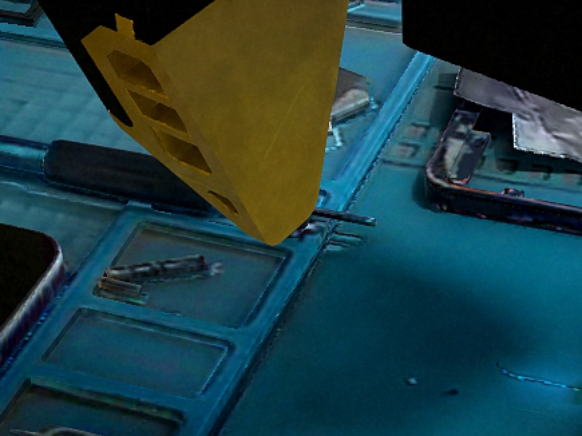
**Question:** Measure how far the black slotted tray at [31, 12] and point [574, 15] are from each other. In inches, please. Roughly is fine. Return JSON.
**Answer:** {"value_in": 12}

**Question:** How far back from the lens is the black slotted tray at [31, 12]? In inches, please. Roughly is fine. Return JSON.
**Answer:** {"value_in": 20}

**Question:** What's the length of the vector from point [305, 194] to point [103, 82]? In inches, please. Roughly is fine. Return JSON.
**Answer:** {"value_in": 2}

**Question:** Now find how far point [248, 145] is from point [435, 138]. In inches, please. Roughly is fine. Return JSON.
**Answer:** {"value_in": 6}

**Question:** Is the camera more than 20 inches away from point [303, 391]? Return JSON.
**Answer:** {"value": false}

**Question:** Between point [305, 194] and point [435, 138], which is at greater depth? Return JSON.
**Answer:** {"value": "point [435, 138]"}

**Question:** Point [574, 15] and point [103, 82]: how much farther off is the second one? In inches, please. Roughly is fine. Return JSON.
**Answer:** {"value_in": 3}

